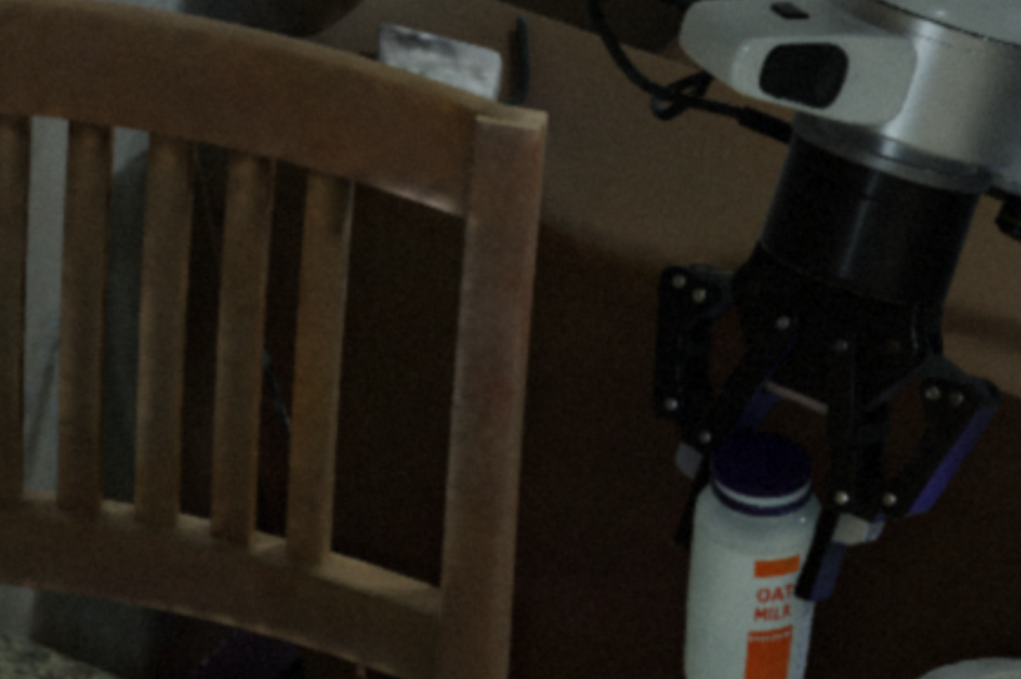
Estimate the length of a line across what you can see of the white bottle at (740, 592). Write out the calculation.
True span ≈ 4.3 cm
Edges: (688, 589), (796, 596)
Apparent span = √((796 − 688)² + (596 − 589)²) = 108 px
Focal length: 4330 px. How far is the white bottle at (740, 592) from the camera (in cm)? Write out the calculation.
Distance from the camera = focal length × true span / apparent span = 4330 × 4.3 / 108 = 172.4 cm
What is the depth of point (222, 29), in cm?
233.9
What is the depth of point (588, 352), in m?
2.893
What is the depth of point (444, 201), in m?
2.332
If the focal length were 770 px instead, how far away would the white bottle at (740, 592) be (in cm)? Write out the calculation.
Distance from the camera = focal length × true span / apparent span = 770 × 4.3 / 108 = 30.7 cm
